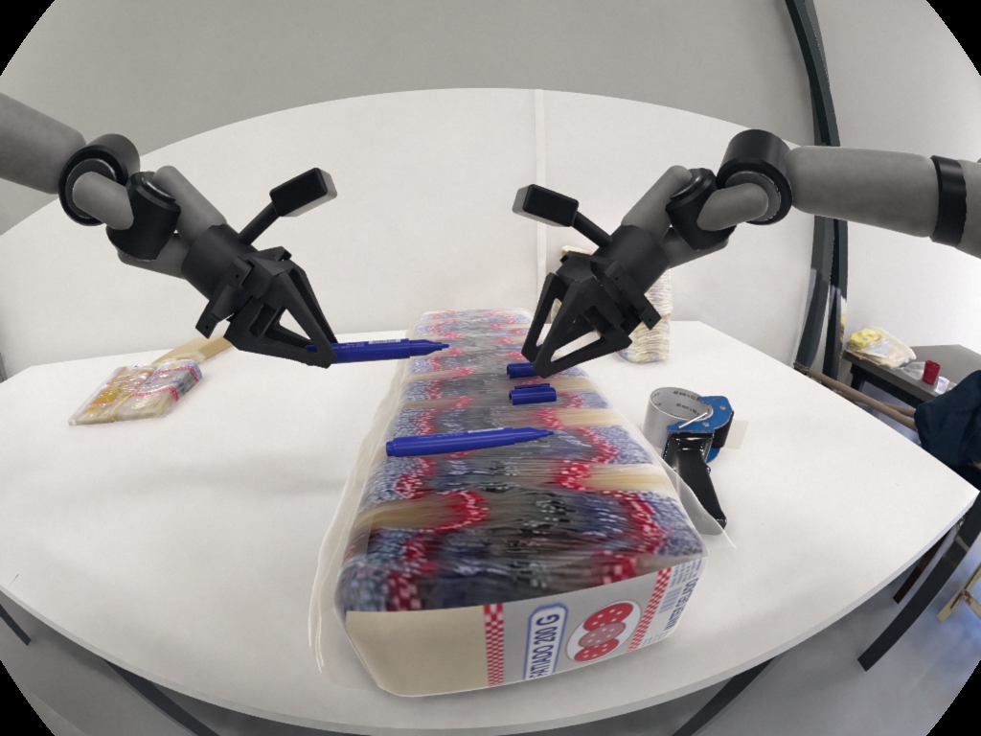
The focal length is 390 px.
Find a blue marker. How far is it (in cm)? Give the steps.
Position in the image: (393, 447)
Edges: (386, 448), (553, 433)
Size in pixels = √((553 − 386)² + (448 − 433)²) = 168 px
Physical size ≈ 12.3 cm
Distance from the camera = focal length × physical size / size in pixels = 390 × 12.3 / 168 = 28.6 cm
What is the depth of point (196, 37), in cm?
62.8
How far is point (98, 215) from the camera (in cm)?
16.0
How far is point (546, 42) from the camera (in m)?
0.771
